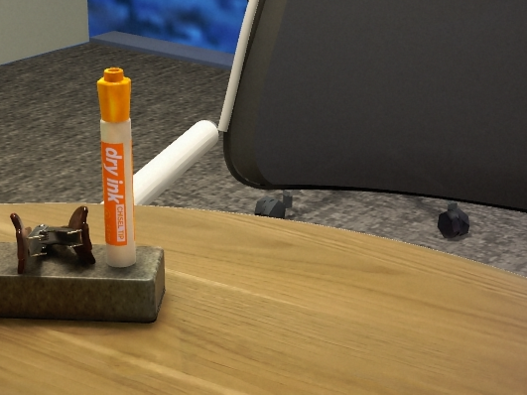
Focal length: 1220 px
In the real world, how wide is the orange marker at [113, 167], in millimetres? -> About 17 millimetres.
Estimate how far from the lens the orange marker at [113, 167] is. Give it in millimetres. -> About 706 millimetres.
